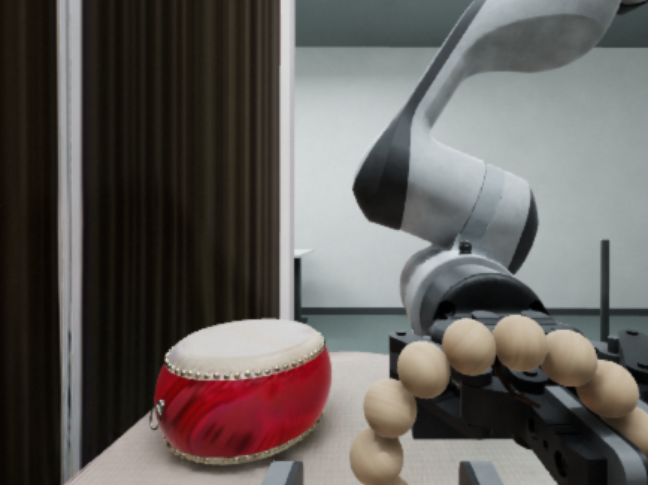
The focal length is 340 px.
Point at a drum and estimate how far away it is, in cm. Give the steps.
Position in the image: (260, 400)
Endpoints: (155, 391), (329, 391)
Size in the image = 329 - 155 = 174 px
Physical size ≈ 21.5 cm
Depth = focal length * physical size / size in the image = 340 * 21.5 / 174 = 42.0 cm
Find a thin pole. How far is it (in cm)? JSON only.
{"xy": [605, 288], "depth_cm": 100.6}
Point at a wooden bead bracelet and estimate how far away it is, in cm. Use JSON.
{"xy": [569, 369], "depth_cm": 8.9}
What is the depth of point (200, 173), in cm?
86.0
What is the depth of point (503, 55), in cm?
35.0
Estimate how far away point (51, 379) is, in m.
0.641
